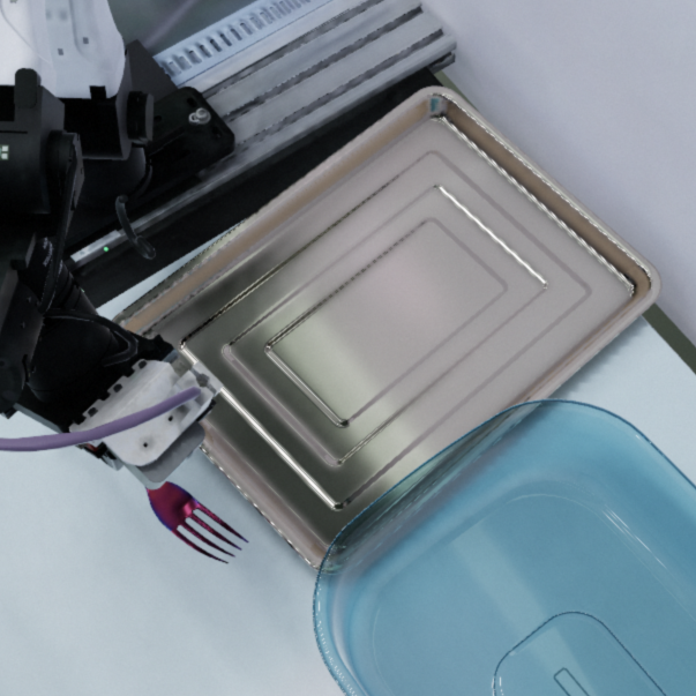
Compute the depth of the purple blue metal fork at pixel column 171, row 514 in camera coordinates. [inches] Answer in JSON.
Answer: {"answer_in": 39.4}
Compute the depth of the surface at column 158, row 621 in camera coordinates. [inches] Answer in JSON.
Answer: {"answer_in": 41.0}
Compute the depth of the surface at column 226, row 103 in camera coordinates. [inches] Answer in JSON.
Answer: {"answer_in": 48.6}
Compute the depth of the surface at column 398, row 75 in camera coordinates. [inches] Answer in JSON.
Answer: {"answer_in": 49.2}
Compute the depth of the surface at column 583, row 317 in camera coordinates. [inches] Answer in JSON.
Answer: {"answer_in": 45.0}
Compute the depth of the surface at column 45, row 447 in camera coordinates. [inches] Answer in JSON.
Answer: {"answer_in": 30.1}
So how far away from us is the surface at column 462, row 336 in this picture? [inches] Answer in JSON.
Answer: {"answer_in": 44.7}
